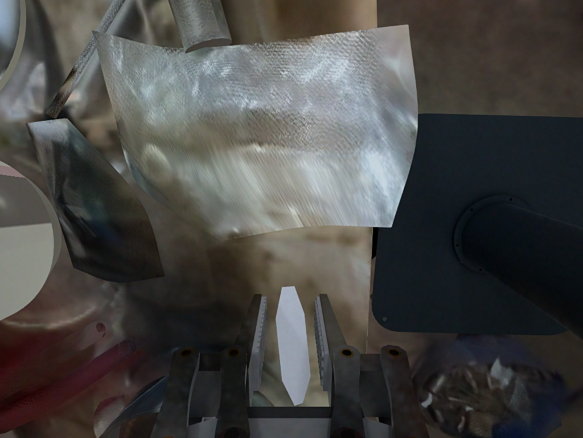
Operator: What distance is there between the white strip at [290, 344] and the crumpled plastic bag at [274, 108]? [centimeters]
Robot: 15.3 cm
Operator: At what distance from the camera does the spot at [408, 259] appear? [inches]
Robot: 31.0 in
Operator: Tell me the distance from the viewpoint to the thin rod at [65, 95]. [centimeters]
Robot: 18.0 cm
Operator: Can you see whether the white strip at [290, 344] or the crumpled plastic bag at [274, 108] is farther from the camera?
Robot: the white strip
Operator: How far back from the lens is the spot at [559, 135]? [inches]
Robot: 28.1 in
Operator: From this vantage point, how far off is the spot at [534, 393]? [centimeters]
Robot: 99.9 cm
